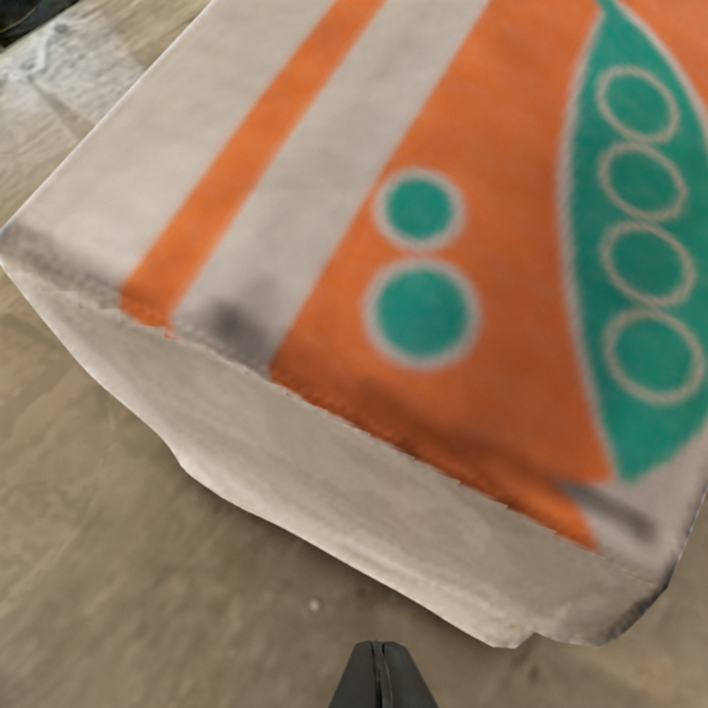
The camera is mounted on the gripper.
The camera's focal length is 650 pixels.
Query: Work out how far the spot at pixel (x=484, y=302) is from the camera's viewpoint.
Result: 72 mm
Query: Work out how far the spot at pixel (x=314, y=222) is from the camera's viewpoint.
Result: 75 mm
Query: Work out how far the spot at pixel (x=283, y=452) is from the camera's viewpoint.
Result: 84 mm
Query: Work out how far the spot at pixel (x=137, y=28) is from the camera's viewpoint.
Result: 249 mm
